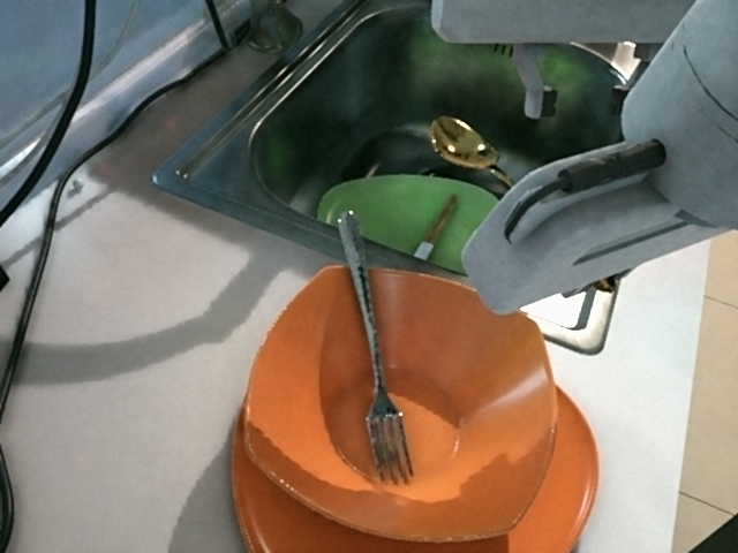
camera proximity the spot at (135, 301) vs the spot at (708, 285): The spot at (135, 301).
the metal fork at (354, 242) distance to camera: 48 centimetres.
spatial distance the metal spoon at (480, 152) to the metal fork at (354, 242): 11 centimetres.
the spot at (128, 509) compared to the metal spoon at (480, 152), nearer: The spot at (128, 509).
spatial distance the spot at (132, 326) to the spot at (708, 285): 167 centimetres.
the spot at (75, 544) vs the spot at (230, 348) farther: The spot at (230, 348).
estimated depth of the spot at (132, 326): 51 centimetres.
